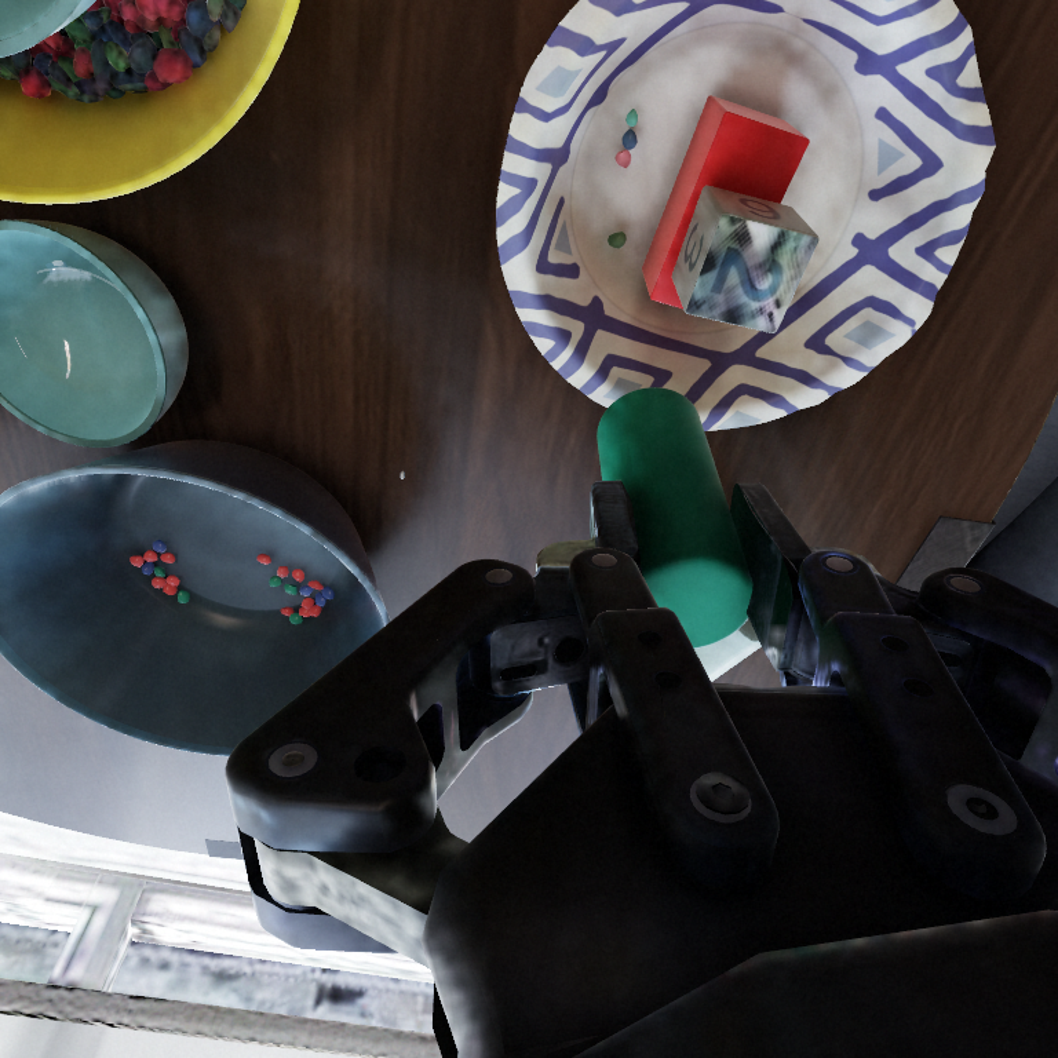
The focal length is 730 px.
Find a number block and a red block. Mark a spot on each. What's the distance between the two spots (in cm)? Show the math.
Number block: pixel (718, 276), depth ≈ 21.2 cm
Red block: pixel (750, 154), depth ≈ 21.9 cm
Gap in the image plane ≈ 4.1 cm
Depth gap = 21.9 - 21.2 = 0.7 cm
Total distance = √(gap in the image plane² + depth gap²) = √(4.1² + 0.7²) = 4.2 cm
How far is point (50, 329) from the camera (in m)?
0.281
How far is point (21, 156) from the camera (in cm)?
20.1
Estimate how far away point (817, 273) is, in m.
0.266
